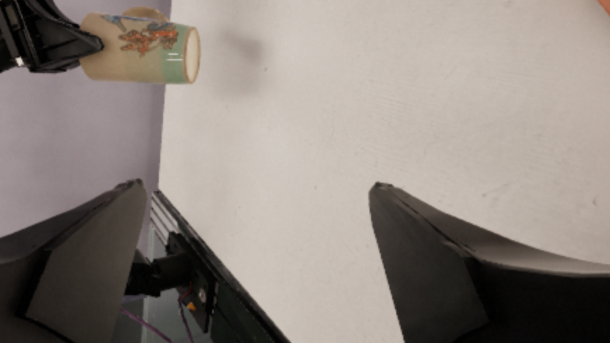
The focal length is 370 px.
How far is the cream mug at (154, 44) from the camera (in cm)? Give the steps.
Actual span ~ 12.7 cm
Opposite edges: (104, 44), (200, 44)
Span in pixels = 200 - 104 = 96 px
Depth = focal length * actual span / span in pixels = 370 * 12.7 / 96 = 48.9 cm
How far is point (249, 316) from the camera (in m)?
0.585
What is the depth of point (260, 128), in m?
0.543
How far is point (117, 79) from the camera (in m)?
0.497
